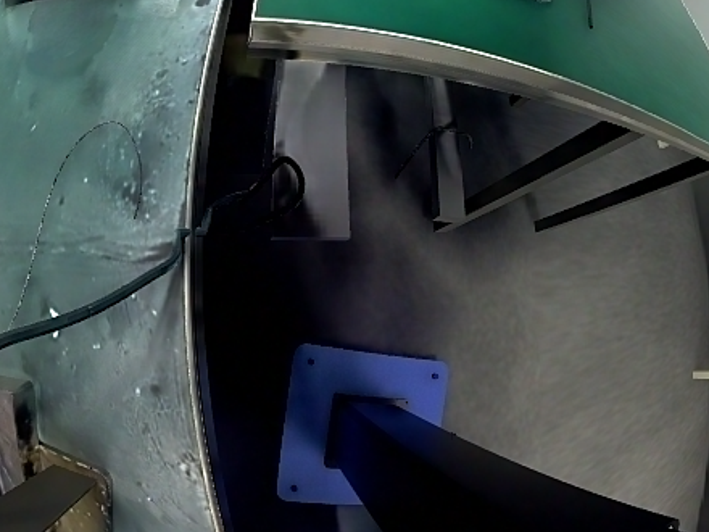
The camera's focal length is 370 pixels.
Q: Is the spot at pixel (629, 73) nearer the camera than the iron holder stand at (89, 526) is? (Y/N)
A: N
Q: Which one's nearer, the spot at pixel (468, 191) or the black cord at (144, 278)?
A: the black cord at (144, 278)
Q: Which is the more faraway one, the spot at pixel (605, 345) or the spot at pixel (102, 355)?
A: the spot at pixel (605, 345)
